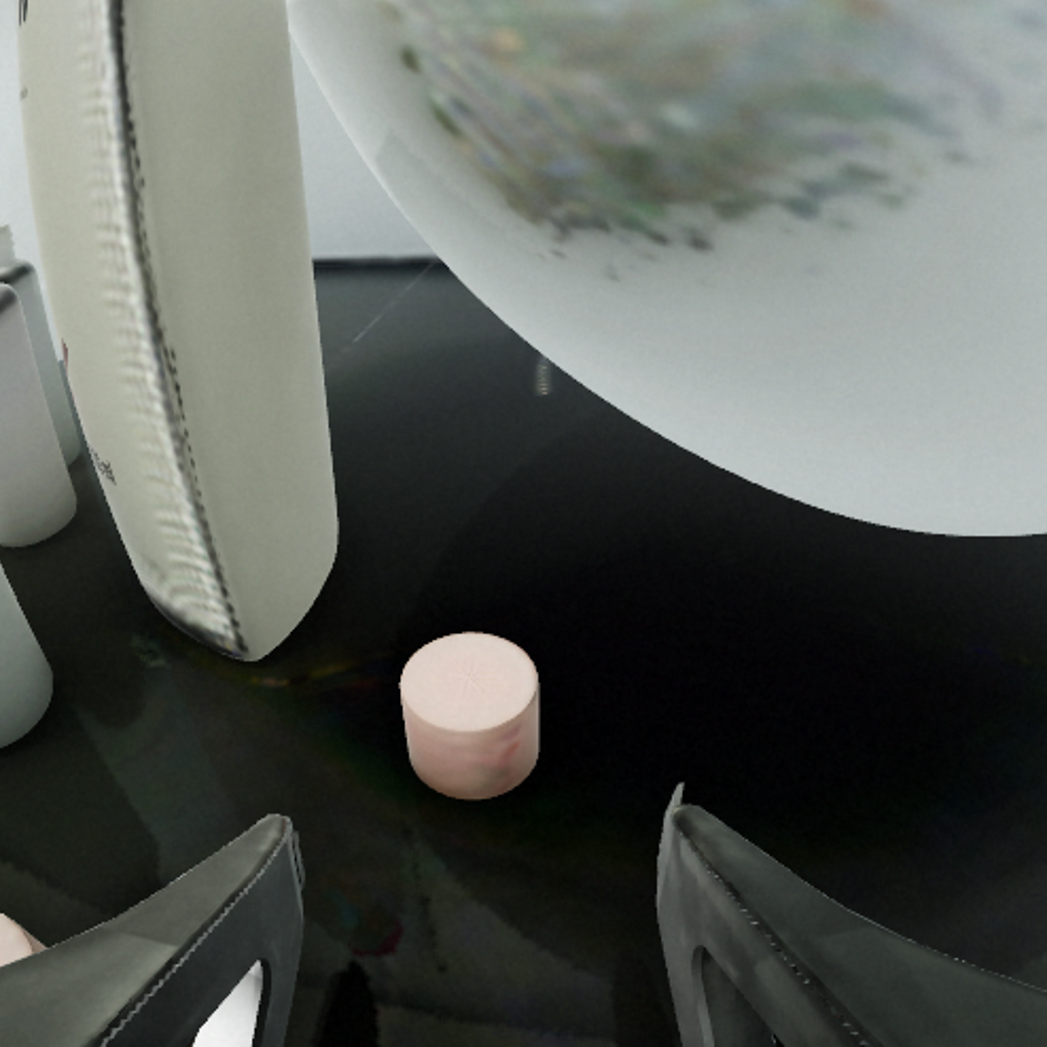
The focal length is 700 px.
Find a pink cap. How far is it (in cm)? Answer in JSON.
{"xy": [477, 728], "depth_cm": 10.4}
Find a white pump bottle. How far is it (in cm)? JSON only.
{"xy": [206, 454], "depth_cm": 11.9}
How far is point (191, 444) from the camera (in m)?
0.12
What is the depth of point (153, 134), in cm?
9.5
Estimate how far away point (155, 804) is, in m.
0.11
